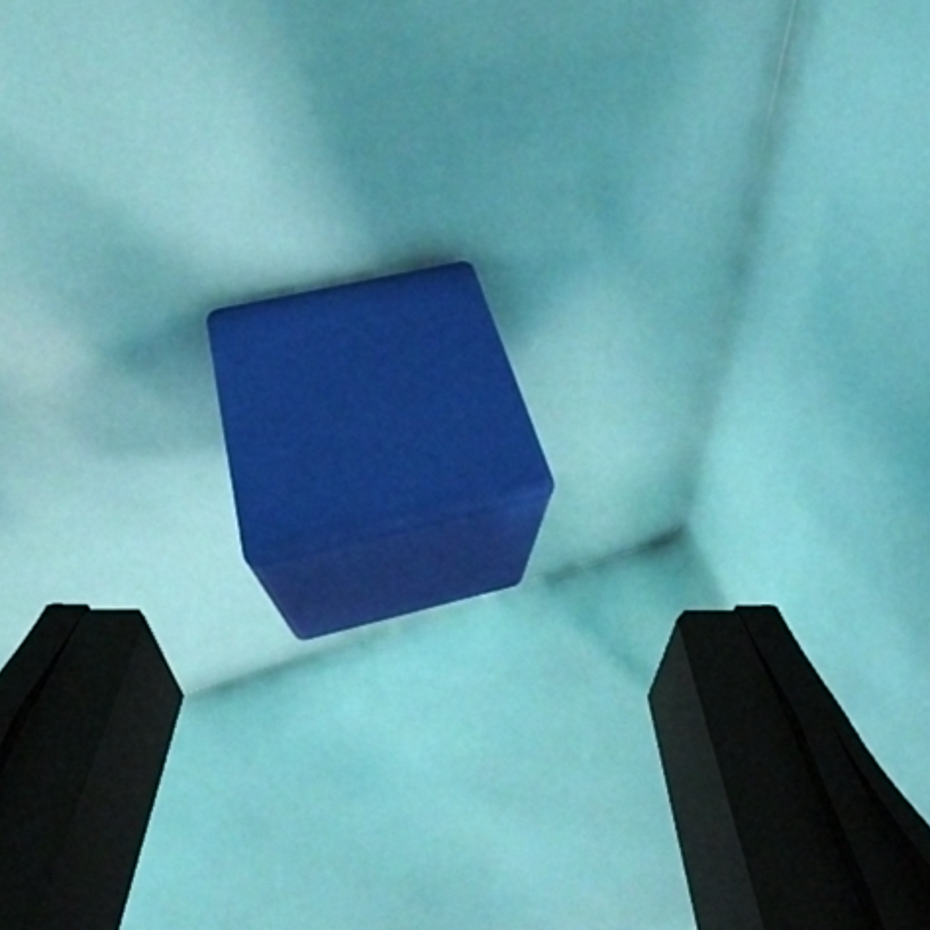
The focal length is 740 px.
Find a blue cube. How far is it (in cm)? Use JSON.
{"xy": [414, 395], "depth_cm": 8.3}
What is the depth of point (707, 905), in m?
0.08
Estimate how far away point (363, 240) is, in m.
0.09
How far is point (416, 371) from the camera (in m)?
0.09
